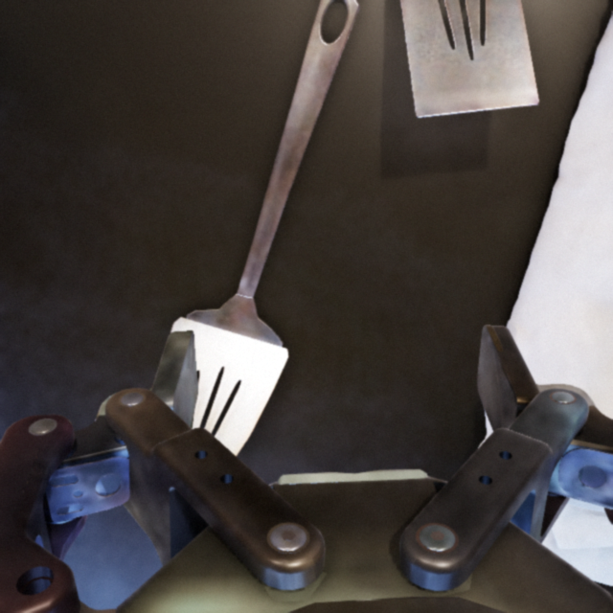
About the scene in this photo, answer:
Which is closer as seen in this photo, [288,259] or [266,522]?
[266,522]

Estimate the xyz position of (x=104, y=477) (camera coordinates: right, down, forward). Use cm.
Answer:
(-4.4, 3.7, 16.0)

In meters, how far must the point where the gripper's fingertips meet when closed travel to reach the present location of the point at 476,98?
0.144

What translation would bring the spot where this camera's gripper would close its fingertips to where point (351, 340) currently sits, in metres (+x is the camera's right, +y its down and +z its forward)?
(0.014, 0.008, 0.153)

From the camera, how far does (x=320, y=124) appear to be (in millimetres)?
355

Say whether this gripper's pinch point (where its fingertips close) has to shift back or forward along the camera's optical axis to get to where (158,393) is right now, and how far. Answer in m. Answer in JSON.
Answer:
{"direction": "back", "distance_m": 0.046}

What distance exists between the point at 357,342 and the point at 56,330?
0.501ft

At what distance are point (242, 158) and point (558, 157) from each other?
0.153 m

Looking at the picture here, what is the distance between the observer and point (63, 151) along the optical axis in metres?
0.358

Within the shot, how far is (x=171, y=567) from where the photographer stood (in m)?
0.126

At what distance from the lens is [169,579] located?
0.401 ft

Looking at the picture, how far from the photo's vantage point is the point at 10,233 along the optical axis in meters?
0.365

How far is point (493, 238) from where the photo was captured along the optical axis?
363 millimetres

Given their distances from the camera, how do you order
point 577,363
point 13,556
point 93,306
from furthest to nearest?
point 93,306 → point 577,363 → point 13,556

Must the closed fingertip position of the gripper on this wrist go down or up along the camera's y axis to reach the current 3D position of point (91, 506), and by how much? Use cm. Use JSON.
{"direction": "down", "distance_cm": 3.4}

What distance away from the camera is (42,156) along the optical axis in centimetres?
35.8

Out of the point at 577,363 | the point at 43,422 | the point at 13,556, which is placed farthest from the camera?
the point at 577,363

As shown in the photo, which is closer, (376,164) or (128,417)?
(128,417)

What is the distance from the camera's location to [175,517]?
14.7 cm

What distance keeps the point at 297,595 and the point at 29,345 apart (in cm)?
29.2

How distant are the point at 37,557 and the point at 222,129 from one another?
0.869ft

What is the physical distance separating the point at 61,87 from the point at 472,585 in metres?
0.313

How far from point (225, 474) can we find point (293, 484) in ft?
0.054

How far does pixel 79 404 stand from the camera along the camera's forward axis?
0.379 m

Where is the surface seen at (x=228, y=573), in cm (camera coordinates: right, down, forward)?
(-1.3, 4.5, 12.3)

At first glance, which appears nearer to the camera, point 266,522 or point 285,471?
point 266,522

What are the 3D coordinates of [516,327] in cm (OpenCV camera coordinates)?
(10.2, 1.0, 35.7)
